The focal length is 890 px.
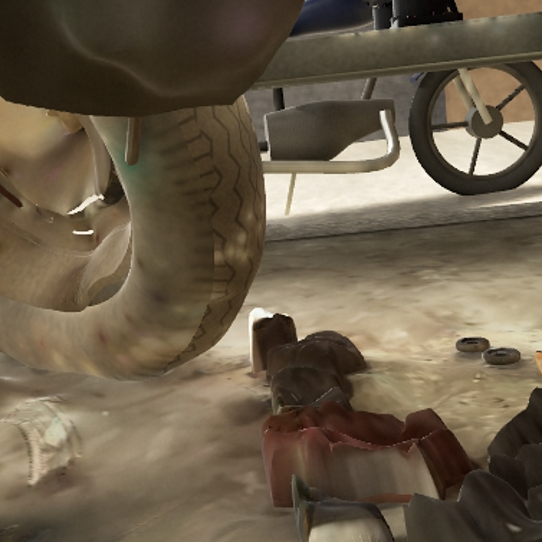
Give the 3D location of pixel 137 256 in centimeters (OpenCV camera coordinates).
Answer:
(-9.4, -1.0, 62.4)

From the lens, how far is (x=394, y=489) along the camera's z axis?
45.7cm

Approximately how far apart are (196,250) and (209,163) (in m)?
0.07

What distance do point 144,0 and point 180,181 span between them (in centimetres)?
24.9

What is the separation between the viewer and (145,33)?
1.051 ft

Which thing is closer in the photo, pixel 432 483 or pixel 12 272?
pixel 432 483

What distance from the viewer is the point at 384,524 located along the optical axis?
0.40m

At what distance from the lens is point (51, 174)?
2.483ft

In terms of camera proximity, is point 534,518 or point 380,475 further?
point 380,475

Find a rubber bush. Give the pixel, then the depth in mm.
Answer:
(512, 352), 672 mm

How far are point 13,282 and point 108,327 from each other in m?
0.13

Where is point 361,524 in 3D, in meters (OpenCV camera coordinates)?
(0.041, 0.114, 0.397)

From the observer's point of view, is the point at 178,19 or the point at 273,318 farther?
the point at 273,318

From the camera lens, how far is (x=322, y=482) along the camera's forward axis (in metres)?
0.48

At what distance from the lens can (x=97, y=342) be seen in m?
0.71

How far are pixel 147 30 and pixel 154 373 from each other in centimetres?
43.9

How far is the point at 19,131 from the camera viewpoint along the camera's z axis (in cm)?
74.8

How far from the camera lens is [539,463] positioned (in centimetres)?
45.3
